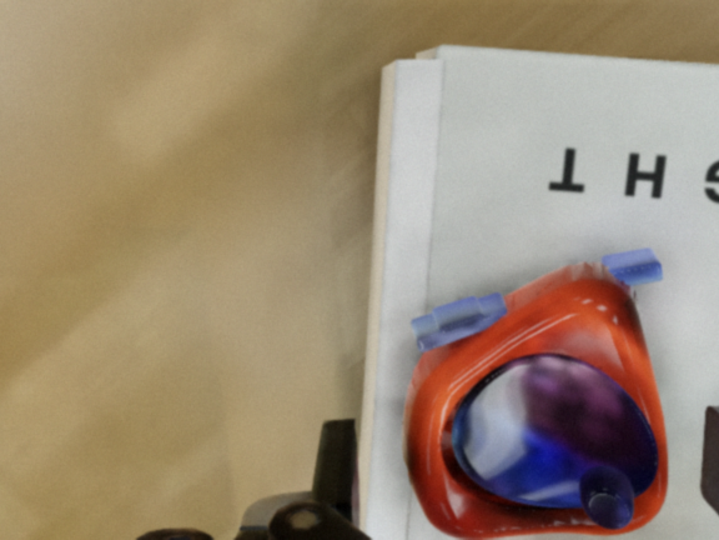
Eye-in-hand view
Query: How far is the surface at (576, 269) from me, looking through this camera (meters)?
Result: It's roughly 0.153m from the lens.
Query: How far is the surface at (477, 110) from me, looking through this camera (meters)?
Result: It's roughly 0.162m from the lens.
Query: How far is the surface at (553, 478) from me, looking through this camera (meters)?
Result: It's roughly 0.148m from the lens.
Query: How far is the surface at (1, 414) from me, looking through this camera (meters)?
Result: It's roughly 0.298m from the lens.
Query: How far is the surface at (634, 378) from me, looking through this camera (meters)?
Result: It's roughly 0.147m from the lens.
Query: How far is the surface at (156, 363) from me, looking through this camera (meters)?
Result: It's roughly 0.293m from the lens.
